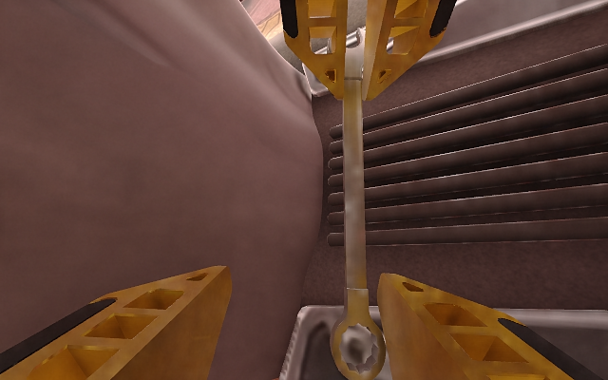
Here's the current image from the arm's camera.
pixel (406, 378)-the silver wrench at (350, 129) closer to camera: pixel (406, 378)
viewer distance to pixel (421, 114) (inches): 8.7
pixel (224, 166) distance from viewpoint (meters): 0.184
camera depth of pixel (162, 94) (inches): 6.2
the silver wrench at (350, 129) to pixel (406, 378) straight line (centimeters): 9.7
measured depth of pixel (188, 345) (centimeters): 6.4
